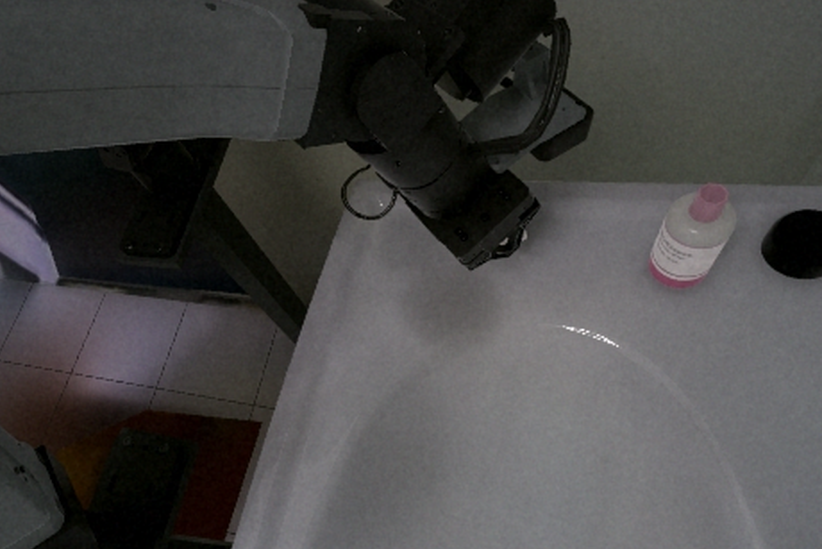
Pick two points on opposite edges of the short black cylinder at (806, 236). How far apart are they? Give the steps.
True span ≈ 5.4 cm
Edge pixels: (806, 209), (806, 278)
Apparent span = 278 - 209 = 69 px
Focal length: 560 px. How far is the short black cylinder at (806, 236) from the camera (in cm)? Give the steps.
Depth = focal length · true span / apparent span = 560 · 5.4 / 69 = 43.8 cm
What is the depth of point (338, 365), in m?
0.508
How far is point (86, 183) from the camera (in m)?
1.158
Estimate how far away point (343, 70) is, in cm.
23.7
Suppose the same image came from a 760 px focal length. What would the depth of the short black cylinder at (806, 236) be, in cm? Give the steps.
Depth = focal length · true span / apparent span = 760 · 5.4 / 69 = 59.5 cm
